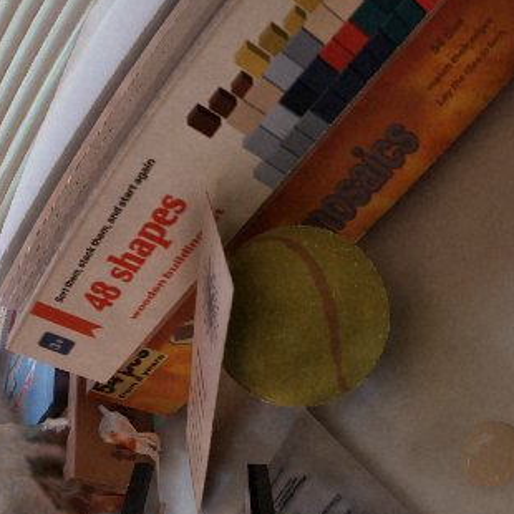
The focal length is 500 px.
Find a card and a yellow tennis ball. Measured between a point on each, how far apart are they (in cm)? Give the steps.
Card: pixel (209, 304), depth ≈ 15.7 cm
Yellow tennis ball: pixel (305, 294), depth ≈ 14.1 cm
Gap across the image ≈ 2.8 cm
Depth gap = 15.7 − 14.1 = 1.6 cm
Distance = √(gap across the image² + depth gap²) = √(2.8² + 1.6²) = 3.2 cm
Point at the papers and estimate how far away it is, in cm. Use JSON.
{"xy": [133, 75], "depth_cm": 14.5}
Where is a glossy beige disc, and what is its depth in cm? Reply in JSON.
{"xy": [501, 458], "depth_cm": 11.1}
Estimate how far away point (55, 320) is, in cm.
19.4
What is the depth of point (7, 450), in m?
0.218
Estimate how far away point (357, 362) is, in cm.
14.5
